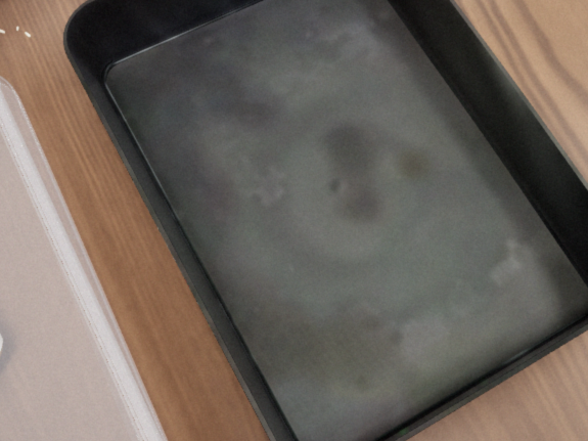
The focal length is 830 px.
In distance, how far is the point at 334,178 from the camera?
44.3 cm

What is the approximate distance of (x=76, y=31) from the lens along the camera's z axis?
44.2 centimetres

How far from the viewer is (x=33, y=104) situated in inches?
18.57

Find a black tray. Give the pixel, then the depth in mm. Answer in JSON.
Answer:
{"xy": [353, 324], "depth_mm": 410}

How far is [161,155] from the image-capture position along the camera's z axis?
0.453 meters

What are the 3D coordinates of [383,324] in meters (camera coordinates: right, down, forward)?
(0.045, 0.052, 0.410)

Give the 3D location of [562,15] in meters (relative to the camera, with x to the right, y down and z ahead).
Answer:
(0.160, -0.122, 0.484)

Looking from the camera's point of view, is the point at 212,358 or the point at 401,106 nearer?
the point at 212,358

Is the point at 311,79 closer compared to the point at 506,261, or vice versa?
the point at 506,261

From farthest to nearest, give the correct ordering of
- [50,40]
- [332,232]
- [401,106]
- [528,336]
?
[50,40], [401,106], [332,232], [528,336]

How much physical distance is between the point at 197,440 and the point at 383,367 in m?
0.096

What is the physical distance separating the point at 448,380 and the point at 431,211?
90 millimetres

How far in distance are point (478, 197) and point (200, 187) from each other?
0.147m

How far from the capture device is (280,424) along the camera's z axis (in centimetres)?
38.5

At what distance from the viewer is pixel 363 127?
45.4 centimetres

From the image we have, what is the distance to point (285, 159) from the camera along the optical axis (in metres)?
0.448

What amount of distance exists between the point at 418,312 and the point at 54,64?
247 mm

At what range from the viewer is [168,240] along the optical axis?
38.6cm
